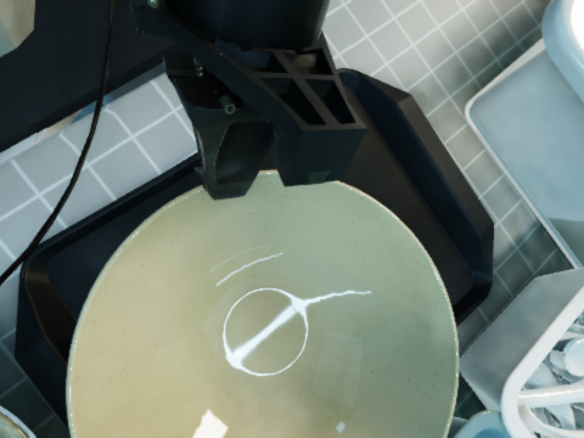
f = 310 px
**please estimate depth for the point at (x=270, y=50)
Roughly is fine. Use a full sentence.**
The camera is separated from the point at (x=270, y=50) by 10 centimetres.

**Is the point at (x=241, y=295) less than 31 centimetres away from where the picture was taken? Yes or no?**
yes

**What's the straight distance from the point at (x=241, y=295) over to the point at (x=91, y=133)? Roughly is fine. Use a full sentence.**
As the crow flies, the point at (x=241, y=295) to the point at (x=91, y=133) is 18 centimetres.

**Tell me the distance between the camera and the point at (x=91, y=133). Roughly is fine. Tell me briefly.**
The depth of the point at (x=91, y=133) is 24 centimetres.

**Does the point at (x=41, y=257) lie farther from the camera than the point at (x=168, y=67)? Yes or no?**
yes

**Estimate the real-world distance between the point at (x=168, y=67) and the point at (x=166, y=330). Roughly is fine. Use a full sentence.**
distance from the point at (x=168, y=67) to the point at (x=166, y=330) is roughly 16 centimetres

